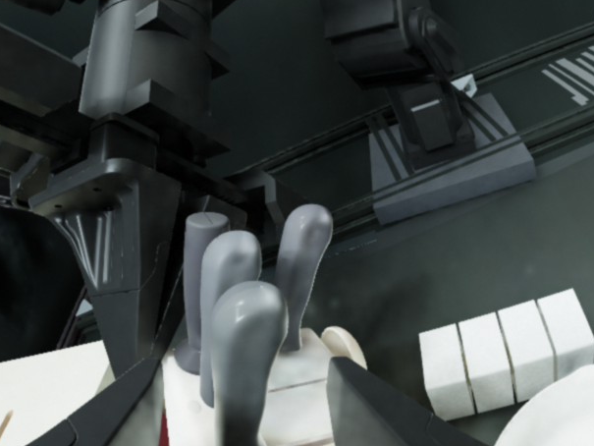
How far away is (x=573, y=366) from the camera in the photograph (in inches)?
8.01

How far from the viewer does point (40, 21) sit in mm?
457

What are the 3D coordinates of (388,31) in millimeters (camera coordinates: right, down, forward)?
(68, -137, 320)

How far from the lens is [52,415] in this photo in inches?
8.23

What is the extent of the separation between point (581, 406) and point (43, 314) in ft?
1.641

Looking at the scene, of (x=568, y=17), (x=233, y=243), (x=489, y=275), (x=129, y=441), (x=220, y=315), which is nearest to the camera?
(x=129, y=441)

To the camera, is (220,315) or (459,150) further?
(459,150)

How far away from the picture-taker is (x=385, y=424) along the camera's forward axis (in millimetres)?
76

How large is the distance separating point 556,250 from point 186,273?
0.257 meters

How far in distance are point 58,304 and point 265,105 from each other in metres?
0.350

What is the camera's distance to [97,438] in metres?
0.065

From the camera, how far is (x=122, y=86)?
0.164 m

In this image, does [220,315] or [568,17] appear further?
[568,17]

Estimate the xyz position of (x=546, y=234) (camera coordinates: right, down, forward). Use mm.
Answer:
(179, 5, 307)

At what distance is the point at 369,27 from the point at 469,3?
291 mm

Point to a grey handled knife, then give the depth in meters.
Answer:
(256, 333), 0.099 meters

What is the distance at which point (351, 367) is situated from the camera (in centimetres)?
10.2

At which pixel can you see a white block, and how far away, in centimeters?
[440, 366], 22.5 centimeters

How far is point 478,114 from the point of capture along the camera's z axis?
17.10 inches
